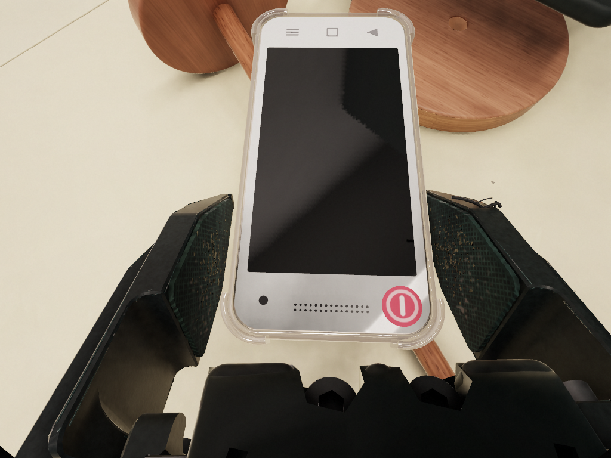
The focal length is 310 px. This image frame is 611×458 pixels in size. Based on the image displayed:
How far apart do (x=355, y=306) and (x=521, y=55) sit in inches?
8.28

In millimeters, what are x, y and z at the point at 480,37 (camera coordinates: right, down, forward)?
(114, -125, 199)

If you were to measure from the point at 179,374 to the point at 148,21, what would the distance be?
0.178 m

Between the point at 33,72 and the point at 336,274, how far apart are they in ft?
0.848

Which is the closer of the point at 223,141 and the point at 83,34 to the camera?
the point at 223,141

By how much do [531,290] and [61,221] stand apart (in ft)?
0.739

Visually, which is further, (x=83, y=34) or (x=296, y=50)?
(x=83, y=34)

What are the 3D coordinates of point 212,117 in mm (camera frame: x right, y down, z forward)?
(-61, -73, 202)

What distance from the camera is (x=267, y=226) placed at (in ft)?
0.321

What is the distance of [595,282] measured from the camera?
0.571 feet

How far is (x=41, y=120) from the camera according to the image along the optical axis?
0.200 metres

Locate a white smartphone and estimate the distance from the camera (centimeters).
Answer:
(346,157), 10.5 centimeters

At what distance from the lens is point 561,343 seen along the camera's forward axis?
0.186 feet

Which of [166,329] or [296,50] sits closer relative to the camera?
[166,329]

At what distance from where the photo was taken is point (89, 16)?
22.4 cm

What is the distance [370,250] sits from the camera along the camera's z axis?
9.5 centimetres

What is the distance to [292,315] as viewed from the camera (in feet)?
0.292

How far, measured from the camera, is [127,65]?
0.212 m
